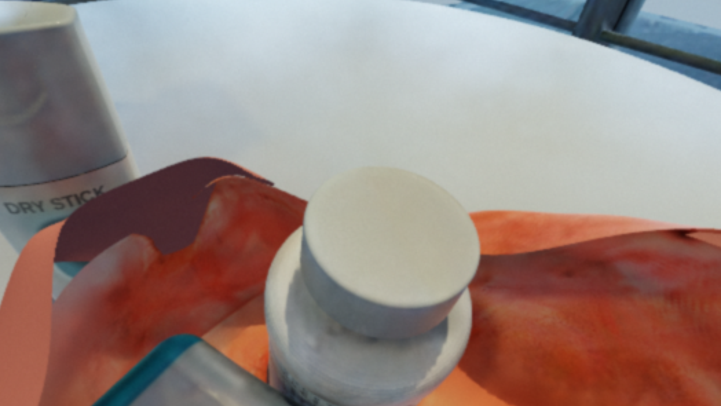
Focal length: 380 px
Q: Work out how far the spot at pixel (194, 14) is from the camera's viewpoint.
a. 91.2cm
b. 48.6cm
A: b. 48.6cm
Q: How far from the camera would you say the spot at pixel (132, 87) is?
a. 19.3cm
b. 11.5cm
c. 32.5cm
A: c. 32.5cm
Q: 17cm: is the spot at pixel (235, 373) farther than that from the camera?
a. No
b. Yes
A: a. No
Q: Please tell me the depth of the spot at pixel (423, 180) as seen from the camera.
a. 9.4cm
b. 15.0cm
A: a. 9.4cm
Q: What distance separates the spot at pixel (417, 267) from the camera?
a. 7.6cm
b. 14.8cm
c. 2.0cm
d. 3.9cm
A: a. 7.6cm
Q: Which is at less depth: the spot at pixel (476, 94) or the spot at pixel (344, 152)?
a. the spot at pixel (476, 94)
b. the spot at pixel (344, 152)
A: b. the spot at pixel (344, 152)
